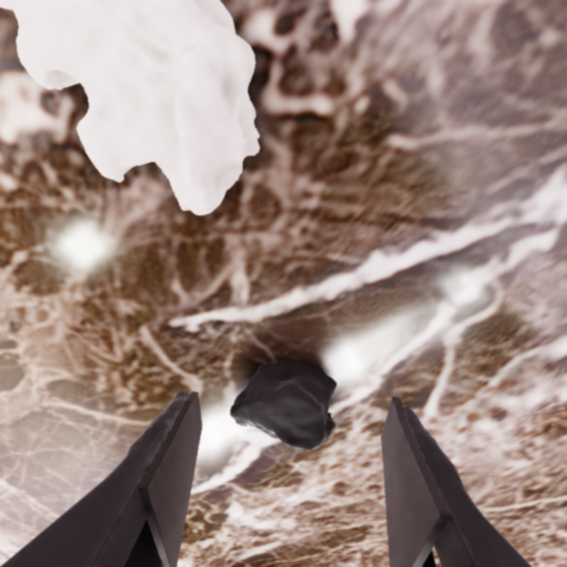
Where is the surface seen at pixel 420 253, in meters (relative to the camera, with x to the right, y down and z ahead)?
(0.031, -0.007, 0.091)

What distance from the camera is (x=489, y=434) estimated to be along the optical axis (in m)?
0.119

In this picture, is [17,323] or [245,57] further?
[17,323]

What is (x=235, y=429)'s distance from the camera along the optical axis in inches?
4.75

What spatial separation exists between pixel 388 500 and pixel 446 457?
24 millimetres

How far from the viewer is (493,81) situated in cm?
7.4

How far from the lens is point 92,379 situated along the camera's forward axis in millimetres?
113

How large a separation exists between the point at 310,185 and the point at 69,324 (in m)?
0.071

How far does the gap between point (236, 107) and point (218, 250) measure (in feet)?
0.119

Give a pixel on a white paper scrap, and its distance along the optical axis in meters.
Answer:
(155,95), 0.060 meters

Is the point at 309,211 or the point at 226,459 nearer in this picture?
the point at 309,211

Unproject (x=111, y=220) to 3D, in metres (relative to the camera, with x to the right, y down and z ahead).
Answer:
(-0.038, -0.014, 0.089)

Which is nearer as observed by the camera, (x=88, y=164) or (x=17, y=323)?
(x=88, y=164)

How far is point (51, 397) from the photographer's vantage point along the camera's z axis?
4.58 inches

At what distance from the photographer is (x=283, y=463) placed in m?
0.128

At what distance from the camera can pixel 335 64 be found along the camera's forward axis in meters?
0.073

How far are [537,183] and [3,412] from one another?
0.153 meters

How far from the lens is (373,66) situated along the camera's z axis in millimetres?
73
